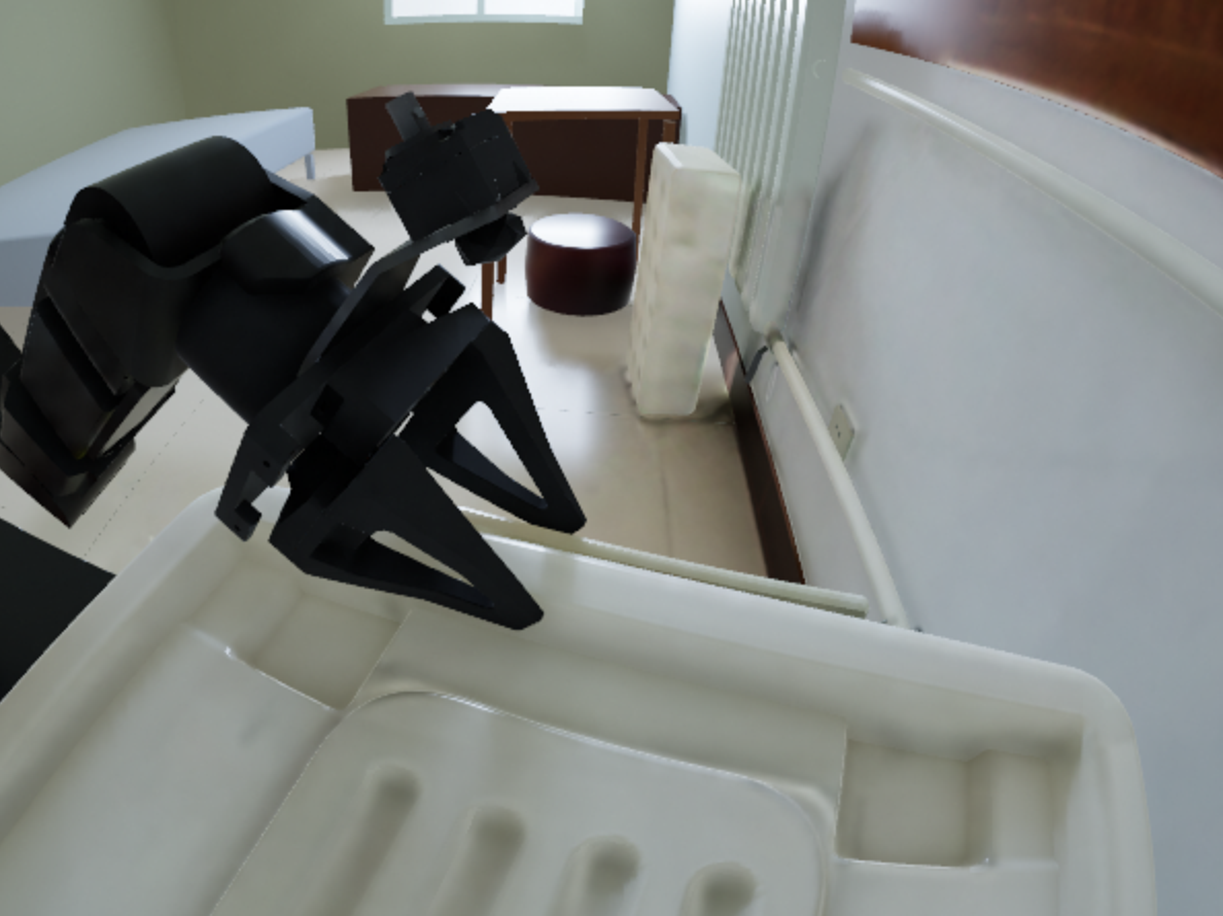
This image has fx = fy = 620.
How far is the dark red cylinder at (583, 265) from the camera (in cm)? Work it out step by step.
Physical size ≈ 34.1 cm
Edges: (525, 265), (636, 265)
Apparent size = 636 − 525 = 111 px
Depth = focal length × physical size / apparent size = 620 × 34.1 / 111 = 190.5 cm
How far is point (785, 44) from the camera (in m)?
0.896
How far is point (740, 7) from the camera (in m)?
1.228
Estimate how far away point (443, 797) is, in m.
0.142
